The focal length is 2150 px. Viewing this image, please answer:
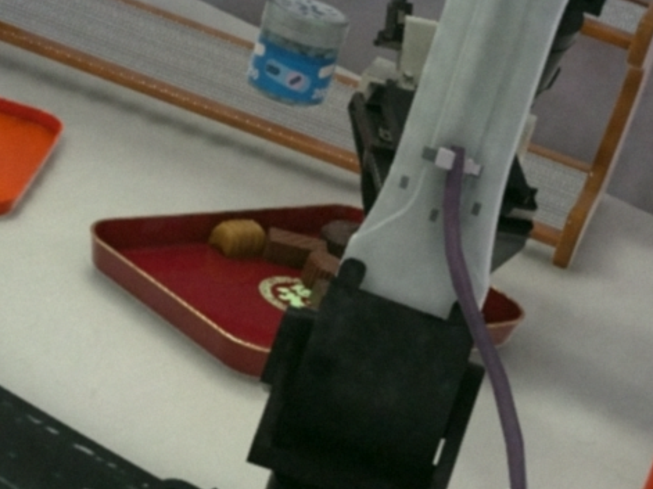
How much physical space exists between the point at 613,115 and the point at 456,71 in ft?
2.244

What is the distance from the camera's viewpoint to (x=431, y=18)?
1.717m

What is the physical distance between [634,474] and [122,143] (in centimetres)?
45.0

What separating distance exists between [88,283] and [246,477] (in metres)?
0.211

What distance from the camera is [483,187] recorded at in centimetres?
86.7

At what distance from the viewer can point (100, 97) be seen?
1524mm

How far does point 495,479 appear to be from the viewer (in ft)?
3.707

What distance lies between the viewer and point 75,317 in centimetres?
117.1

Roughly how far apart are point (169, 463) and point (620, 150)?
659 millimetres

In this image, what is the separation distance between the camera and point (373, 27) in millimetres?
1747

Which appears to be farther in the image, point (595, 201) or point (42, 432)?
point (595, 201)

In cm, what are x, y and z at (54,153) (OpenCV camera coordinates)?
(-17.6, -5.9, 139.6)

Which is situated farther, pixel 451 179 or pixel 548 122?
pixel 548 122

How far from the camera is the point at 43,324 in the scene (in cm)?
115.2

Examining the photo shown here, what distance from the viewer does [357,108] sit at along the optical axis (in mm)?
1241

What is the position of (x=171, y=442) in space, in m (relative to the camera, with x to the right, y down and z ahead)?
(-0.077, 0.098, 1.067)
